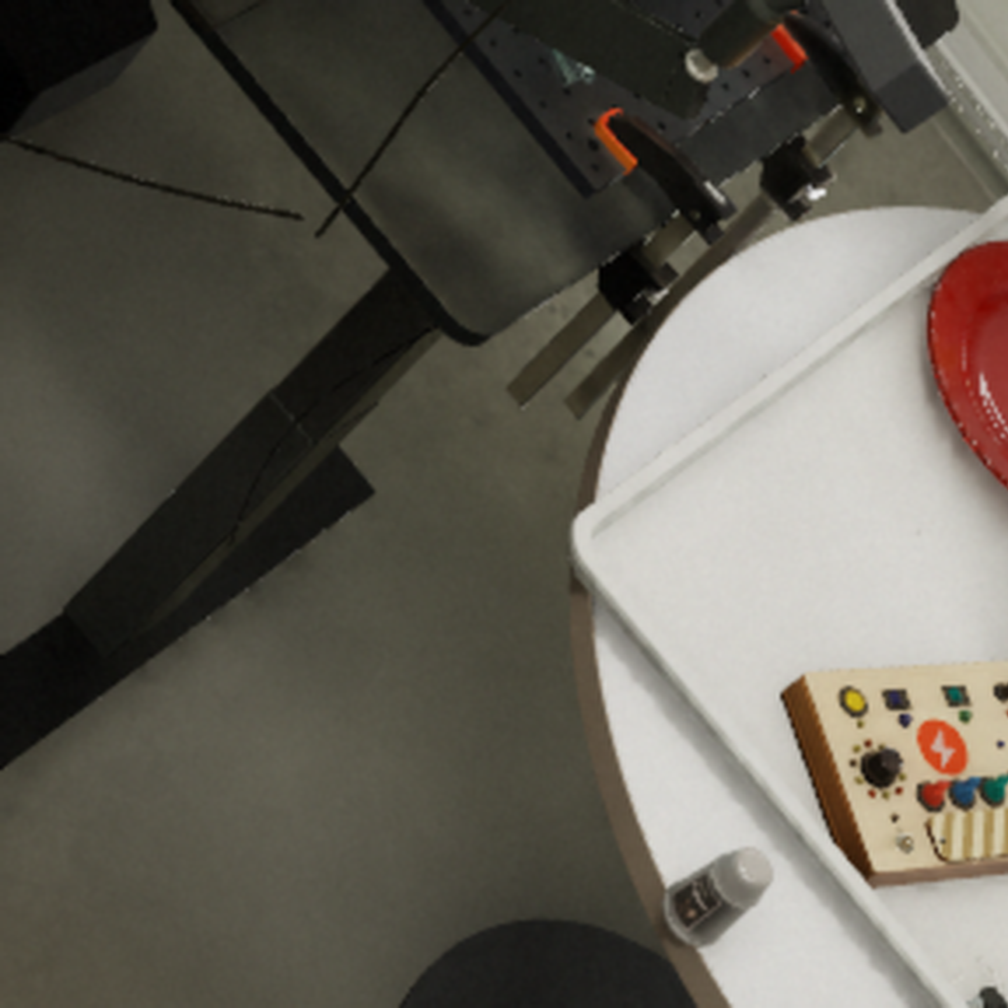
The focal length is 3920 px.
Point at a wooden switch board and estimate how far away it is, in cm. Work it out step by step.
Position in the image: (904, 743)
Opposite edges: (923, 665), (946, 881)
Span in the image = √((946 − 923)² + (881 − 665)²) = 217 px
Actual span ≈ 15.1 cm
Depth = focal length × actual span ÷ span in the image = 3920 × 15.1 ÷ 217 = 272.8 cm
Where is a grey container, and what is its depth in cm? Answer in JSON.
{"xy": [708, 918], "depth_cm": 240.2}
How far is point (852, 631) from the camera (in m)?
2.635
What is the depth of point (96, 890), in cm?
307.4
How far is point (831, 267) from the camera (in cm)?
281.4
